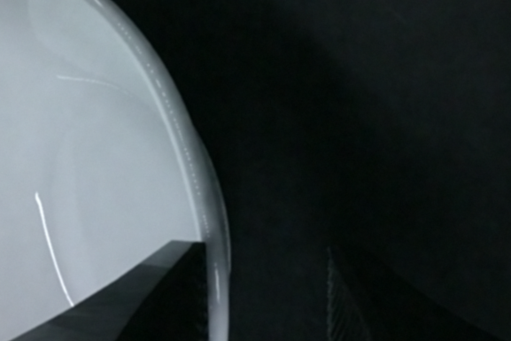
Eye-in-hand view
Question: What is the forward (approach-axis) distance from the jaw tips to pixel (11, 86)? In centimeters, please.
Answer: 8.0 centimeters

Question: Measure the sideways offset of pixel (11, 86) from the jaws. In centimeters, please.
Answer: Left by 7.0 centimeters

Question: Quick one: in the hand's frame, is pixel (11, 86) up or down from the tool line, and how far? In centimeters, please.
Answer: Up by 1.6 centimeters

